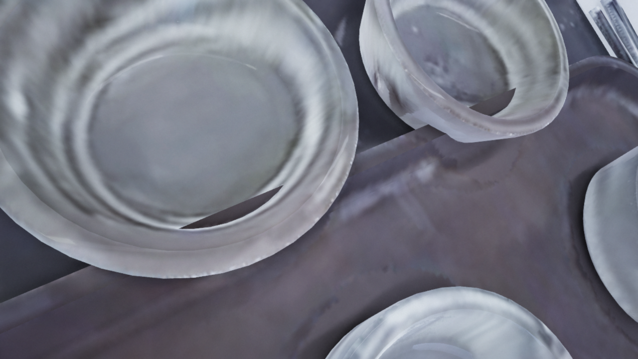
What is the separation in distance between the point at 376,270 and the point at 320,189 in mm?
50

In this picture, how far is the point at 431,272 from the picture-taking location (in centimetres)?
14.3

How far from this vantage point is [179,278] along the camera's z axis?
10.6 centimetres

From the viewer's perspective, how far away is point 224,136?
0.408 ft

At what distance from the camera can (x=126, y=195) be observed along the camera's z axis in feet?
0.350

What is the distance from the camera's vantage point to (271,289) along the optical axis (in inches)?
4.71

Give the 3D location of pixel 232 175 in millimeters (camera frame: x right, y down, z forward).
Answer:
(-30, -1, 121)

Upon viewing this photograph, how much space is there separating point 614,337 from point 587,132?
0.363 feet

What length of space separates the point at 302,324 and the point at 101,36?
116mm

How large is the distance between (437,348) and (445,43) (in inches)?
5.59

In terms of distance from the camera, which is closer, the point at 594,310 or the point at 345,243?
the point at 345,243

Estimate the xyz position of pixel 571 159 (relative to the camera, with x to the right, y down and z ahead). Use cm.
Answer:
(14.0, -1.1, 19.3)

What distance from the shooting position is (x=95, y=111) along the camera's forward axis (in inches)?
4.39

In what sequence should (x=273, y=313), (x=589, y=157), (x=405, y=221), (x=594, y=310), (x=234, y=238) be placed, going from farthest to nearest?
1. (x=589, y=157)
2. (x=594, y=310)
3. (x=405, y=221)
4. (x=273, y=313)
5. (x=234, y=238)

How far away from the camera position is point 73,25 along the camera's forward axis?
0.103 meters

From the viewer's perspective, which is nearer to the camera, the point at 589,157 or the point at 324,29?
the point at 324,29

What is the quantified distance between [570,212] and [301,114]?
0.498ft

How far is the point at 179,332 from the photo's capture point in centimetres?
10.7

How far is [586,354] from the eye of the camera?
0.520 feet

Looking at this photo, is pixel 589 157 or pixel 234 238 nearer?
pixel 234 238

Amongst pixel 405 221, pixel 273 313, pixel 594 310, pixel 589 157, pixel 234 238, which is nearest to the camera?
pixel 234 238

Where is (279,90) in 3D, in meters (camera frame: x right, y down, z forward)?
(-0.015, -0.034, 0.133)

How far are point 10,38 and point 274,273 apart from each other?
0.098 m
